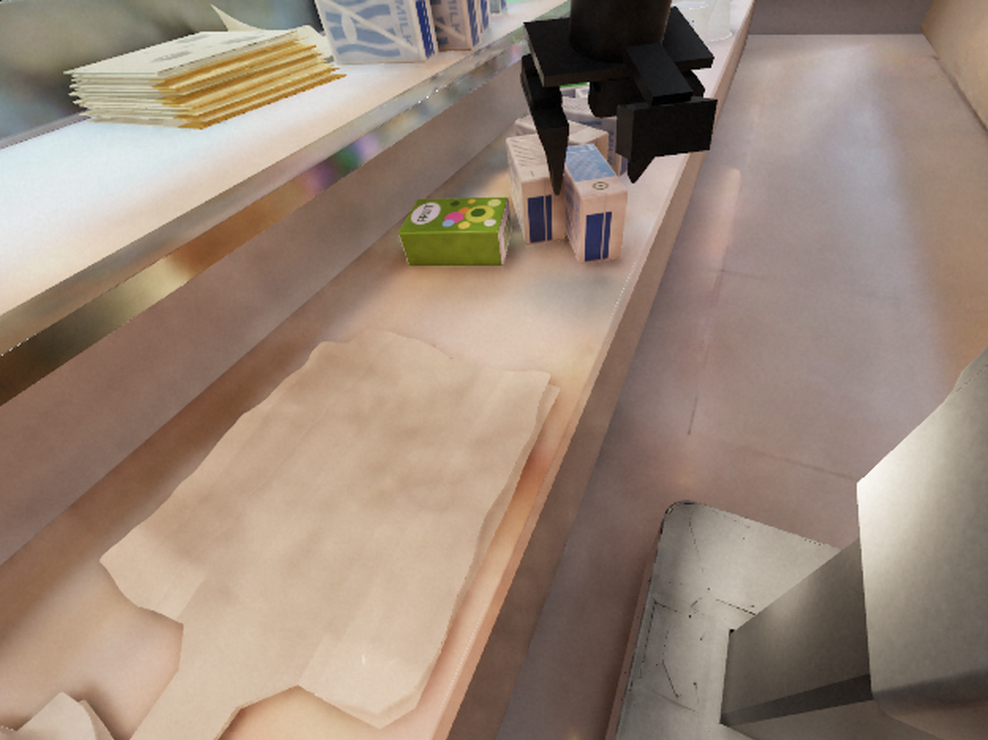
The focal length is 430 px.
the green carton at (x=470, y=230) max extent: 0.106 metres
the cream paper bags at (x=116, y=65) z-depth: 0.360 metres
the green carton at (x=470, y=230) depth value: 0.372 metres
